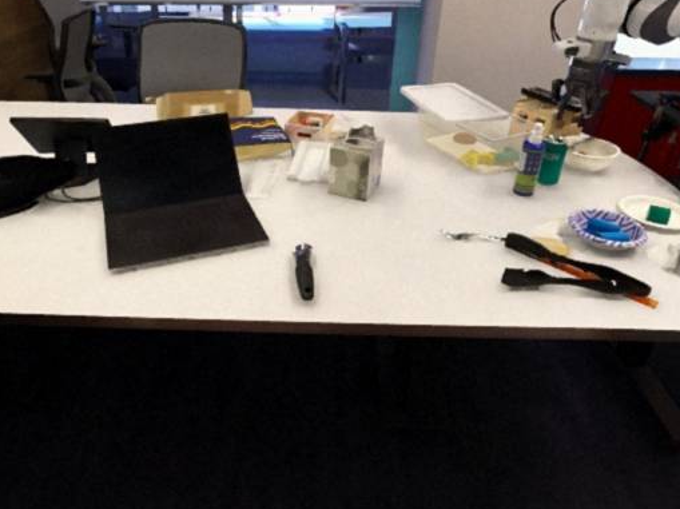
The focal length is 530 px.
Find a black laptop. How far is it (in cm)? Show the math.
Pixel: (170, 198)
Edge pixels: (101, 200), (240, 174)
Apparent span = sqrt((240 - 101)^2 + (200 - 174)^2) = 141 px
Actual span ≈ 34.5 cm
Distance = focal length * actual span / apparent span = 530 * 34.5 / 141 = 129.7 cm
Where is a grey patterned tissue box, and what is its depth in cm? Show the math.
Pixel: (365, 150)
Edge pixels: (352, 198), (359, 128)
Apparent span = sqrt((359 - 352)^2 + (198 - 128)^2) = 70 px
Actual span ≈ 18.3 cm
Distance = focal length * actual span / apparent span = 530 * 18.3 / 70 = 138.6 cm
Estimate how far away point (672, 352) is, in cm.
187.8
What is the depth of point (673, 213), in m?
1.255
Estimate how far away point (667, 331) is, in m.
0.920
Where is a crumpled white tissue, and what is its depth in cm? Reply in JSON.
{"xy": [669, 251], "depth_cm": 111.5}
